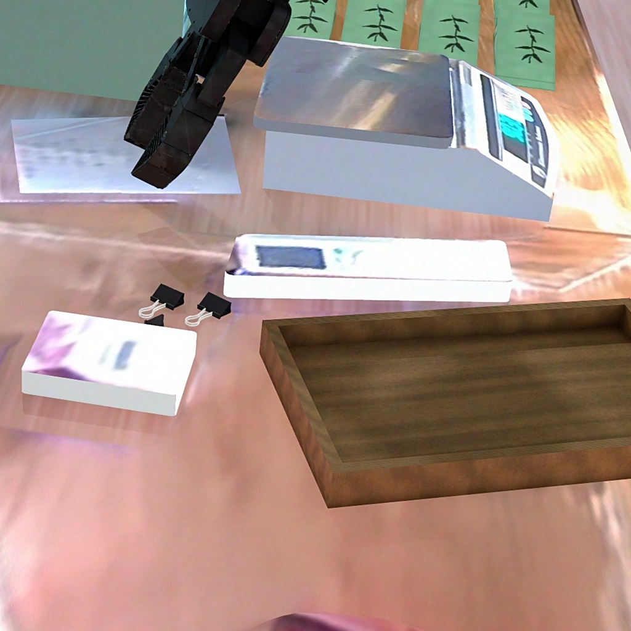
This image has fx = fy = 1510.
The small white box at [87, 344] is approximately 9.7cm in width.
Measured in 3D, the distance from the digital weighing scale at [404, 97] to the black binder clip at [176, 299] is 30.1cm.
